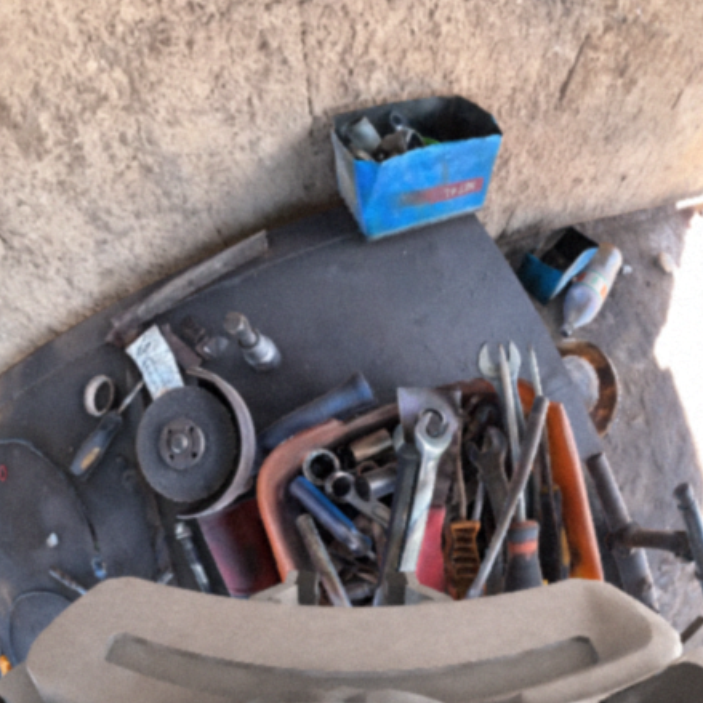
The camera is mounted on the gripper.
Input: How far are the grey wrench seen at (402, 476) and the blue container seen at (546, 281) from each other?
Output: around 66.3 centimeters
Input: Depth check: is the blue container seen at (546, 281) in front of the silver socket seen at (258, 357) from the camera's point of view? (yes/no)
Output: no
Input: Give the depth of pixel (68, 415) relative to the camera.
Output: around 37.2 centimeters
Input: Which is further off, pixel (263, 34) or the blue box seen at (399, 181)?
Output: the blue box seen at (399, 181)
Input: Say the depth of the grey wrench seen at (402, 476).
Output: around 27.2 centimeters
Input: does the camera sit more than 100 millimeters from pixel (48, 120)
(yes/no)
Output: yes
